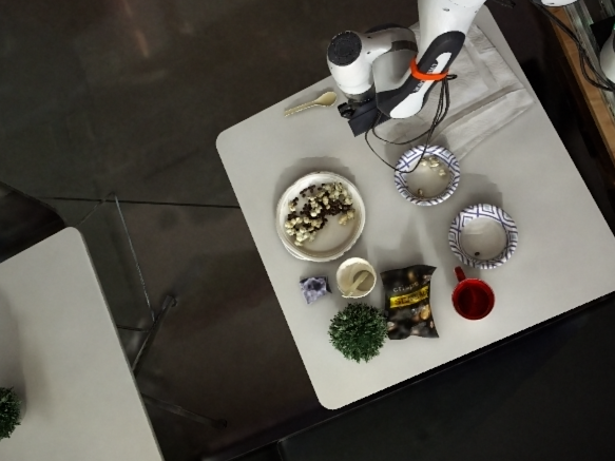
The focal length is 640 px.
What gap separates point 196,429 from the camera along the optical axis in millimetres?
2336

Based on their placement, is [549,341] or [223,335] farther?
[223,335]

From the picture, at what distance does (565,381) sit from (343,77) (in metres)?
0.959

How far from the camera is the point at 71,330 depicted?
169.2 cm

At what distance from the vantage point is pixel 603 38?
145.5 cm

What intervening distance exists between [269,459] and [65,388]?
1.911 ft

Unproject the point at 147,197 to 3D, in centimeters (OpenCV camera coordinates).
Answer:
(-63.3, -12.9, 253.9)

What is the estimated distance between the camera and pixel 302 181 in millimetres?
1587

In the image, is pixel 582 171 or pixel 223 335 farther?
pixel 223 335

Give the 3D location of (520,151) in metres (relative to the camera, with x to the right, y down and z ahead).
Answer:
(0.496, -0.184, 1.488)

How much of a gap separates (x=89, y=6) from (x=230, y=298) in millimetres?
1415

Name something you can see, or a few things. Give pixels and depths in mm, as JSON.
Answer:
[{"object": "patterned bowl", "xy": [431, 190], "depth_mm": 1521}, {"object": "white plate", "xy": [339, 241], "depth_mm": 1557}, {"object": "black snack bag", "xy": [404, 286], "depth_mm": 1469}, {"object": "green potted plant", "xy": [350, 328], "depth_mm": 1410}]

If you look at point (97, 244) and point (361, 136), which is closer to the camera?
point (361, 136)

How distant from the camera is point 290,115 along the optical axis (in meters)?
1.644

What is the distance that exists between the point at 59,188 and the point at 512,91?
1.889 meters

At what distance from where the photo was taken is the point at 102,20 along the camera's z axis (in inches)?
107.29

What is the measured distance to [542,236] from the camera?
144.5 cm

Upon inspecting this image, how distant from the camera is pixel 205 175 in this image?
8.177 ft
